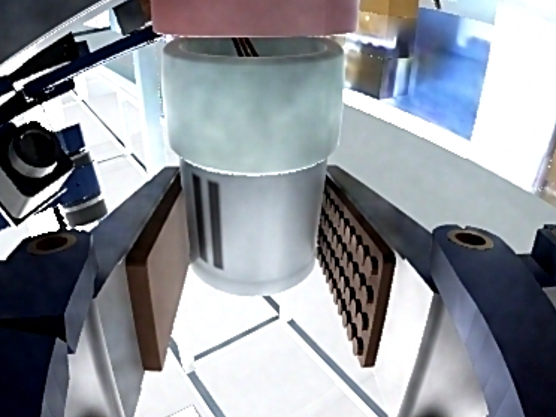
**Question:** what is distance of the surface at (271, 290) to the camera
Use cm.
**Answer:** 8.6 centimeters

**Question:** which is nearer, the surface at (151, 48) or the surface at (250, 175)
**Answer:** the surface at (250, 175)

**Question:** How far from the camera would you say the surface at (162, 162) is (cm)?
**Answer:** 90.3 centimeters

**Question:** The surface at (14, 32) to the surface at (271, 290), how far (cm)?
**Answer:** 7.3 centimeters

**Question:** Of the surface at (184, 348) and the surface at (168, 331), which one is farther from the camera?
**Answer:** the surface at (184, 348)

